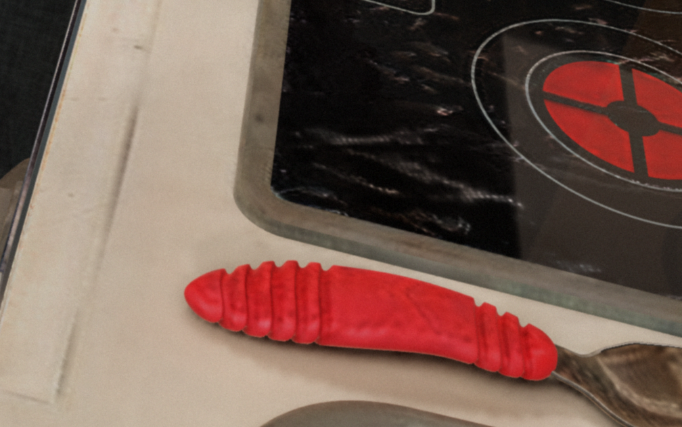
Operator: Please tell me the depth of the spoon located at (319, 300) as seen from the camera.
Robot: 396 mm
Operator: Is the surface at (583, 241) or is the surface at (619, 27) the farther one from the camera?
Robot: the surface at (619, 27)
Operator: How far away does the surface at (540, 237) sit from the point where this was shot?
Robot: 454 mm
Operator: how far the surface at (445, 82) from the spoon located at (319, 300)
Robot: 117 mm
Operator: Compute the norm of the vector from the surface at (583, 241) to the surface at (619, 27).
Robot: 109 mm
